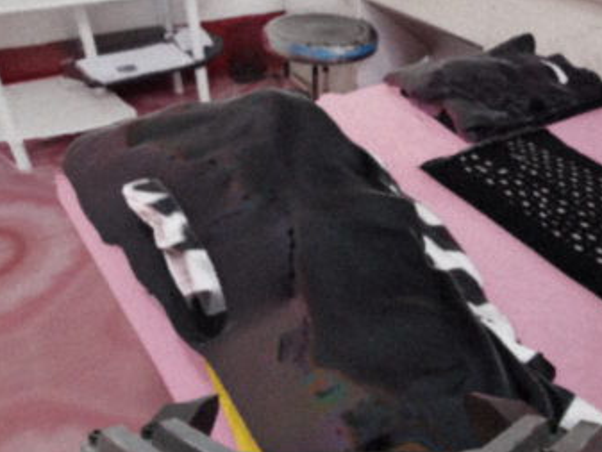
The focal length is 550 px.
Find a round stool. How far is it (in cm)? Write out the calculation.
Location: (309, 47)
Edge pixels: (275, 57), (371, 57)
Apparent size = 371 - 275 = 96 px
Actual size ≈ 26.2 cm
Distance = focal length · actual size / apparent size = 550 · 26.2 / 96 = 150.1 cm
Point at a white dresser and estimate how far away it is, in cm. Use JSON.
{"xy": [468, 6], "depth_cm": 123.6}
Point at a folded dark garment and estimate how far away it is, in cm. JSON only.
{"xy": [511, 72], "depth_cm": 84.4}
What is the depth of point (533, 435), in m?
0.136
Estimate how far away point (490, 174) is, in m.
0.690
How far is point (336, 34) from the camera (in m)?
1.513
